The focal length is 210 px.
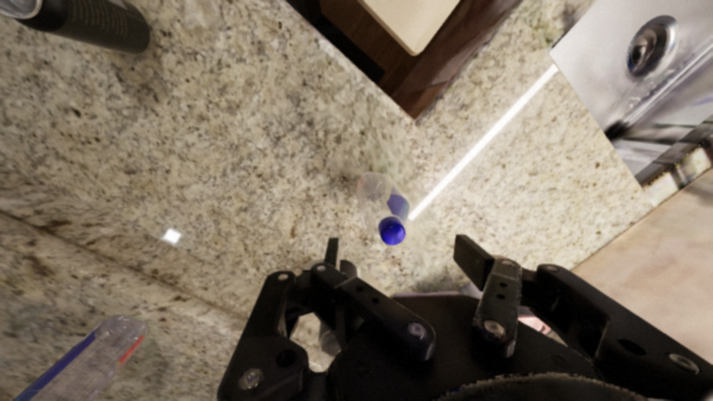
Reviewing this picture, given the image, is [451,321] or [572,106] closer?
[451,321]

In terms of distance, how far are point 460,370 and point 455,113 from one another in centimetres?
39.3

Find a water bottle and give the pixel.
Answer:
[106, 352]

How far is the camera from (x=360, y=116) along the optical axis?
36.2 cm

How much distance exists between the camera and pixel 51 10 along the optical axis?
0.203 meters

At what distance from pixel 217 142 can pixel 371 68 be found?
0.877m

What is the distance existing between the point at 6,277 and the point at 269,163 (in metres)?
0.394

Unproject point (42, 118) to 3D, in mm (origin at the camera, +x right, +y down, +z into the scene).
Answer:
(-491, -128, 334)

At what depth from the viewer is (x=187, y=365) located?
40.1cm

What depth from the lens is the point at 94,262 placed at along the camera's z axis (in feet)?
1.076

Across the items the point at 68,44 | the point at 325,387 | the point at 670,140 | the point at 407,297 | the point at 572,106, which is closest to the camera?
the point at 325,387

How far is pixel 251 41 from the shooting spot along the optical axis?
31.4 centimetres

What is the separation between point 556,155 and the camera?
1.349 ft

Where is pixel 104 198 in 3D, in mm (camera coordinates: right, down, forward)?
(-456, -4, 388)

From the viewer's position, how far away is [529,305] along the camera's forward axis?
0.111m

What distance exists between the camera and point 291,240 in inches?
17.56

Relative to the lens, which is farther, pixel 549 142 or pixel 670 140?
pixel 670 140

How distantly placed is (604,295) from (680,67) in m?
0.892
